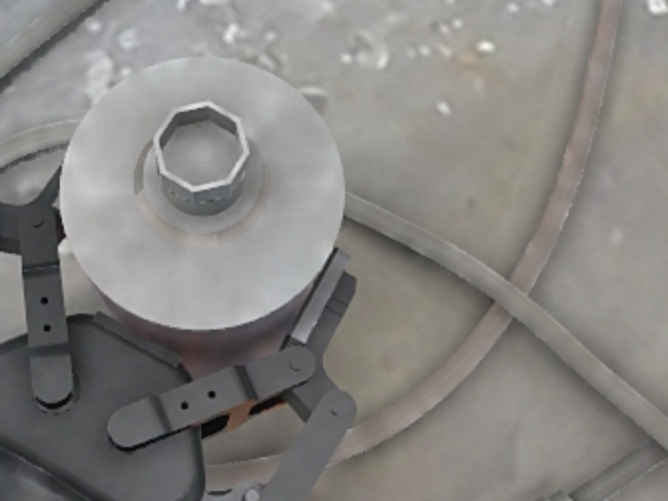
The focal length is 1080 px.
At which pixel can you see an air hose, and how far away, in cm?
[591, 96], 52.6 cm

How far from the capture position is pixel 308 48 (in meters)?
0.530

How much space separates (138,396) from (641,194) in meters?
0.291

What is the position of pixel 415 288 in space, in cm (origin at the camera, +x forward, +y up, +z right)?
(50.7, -1.7, 3.7)

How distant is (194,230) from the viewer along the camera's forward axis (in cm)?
30.3

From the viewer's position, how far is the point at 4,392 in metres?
0.331

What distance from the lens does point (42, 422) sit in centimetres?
33.0

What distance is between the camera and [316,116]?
1.076ft

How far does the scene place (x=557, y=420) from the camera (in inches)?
19.67

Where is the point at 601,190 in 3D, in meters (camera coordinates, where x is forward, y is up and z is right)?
(0.527, 0.029, 0.128)

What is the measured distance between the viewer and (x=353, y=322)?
501 millimetres

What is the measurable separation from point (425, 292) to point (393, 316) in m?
0.019

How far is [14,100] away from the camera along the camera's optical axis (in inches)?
20.08
